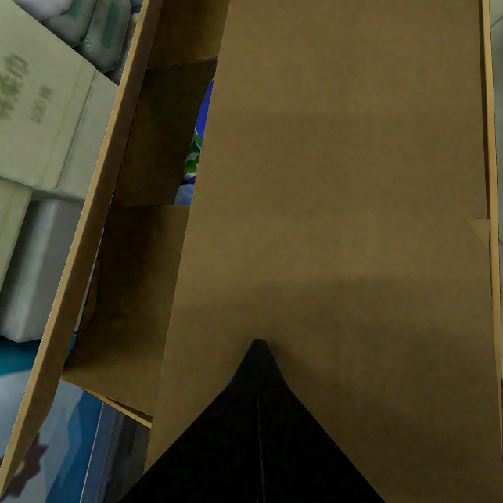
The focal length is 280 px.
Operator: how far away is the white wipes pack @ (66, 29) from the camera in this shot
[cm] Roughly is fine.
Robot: Approx. 30 centimeters.
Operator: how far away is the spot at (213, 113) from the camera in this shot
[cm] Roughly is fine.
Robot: Approx. 13 centimeters.
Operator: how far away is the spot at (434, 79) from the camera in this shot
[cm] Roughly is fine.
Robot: Approx. 14 centimeters.
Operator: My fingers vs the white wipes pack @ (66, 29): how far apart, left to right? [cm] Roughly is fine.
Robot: 21 centimeters to the left.
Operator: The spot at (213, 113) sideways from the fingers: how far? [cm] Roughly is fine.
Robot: 2 centimeters to the left.
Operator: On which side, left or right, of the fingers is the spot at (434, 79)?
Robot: Right.
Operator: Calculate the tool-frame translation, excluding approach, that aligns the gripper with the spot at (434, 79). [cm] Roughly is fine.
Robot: 9 centimeters to the right; 10 centimeters up.
